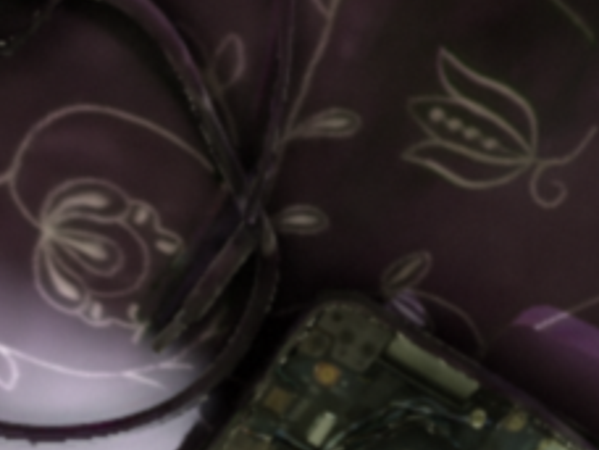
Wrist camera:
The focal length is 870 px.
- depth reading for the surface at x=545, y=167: 23.1 cm
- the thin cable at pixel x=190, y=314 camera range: 23.3 cm
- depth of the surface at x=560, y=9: 21.6 cm
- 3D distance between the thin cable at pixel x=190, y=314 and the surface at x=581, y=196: 11.0 cm
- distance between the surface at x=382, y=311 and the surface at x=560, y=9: 8.9 cm
